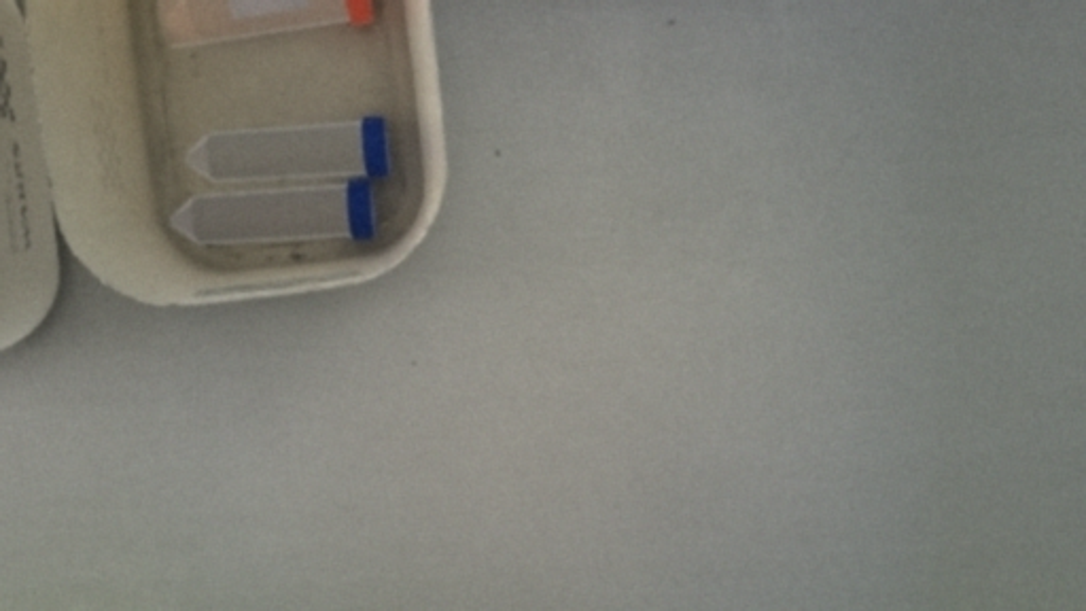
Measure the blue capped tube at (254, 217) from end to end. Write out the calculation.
Actual size ≈ 10.1 cm
Edge pixels: (169, 224), (347, 210)
Size in the image = sqrt((347 - 169)^2 + (224 - 210)^2) = 179 px
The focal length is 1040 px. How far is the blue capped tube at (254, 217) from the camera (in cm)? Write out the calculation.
Distance = focal length * actual size / size in the image = 1040 * 10.1 / 179 = 58.7 cm
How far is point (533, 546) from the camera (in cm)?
63.4
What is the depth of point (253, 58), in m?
0.605
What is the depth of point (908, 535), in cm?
65.9
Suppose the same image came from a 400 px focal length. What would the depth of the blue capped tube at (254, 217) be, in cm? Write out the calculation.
Distance = focal length * actual size / size in the image = 400 * 10.1 / 179 = 22.6 cm
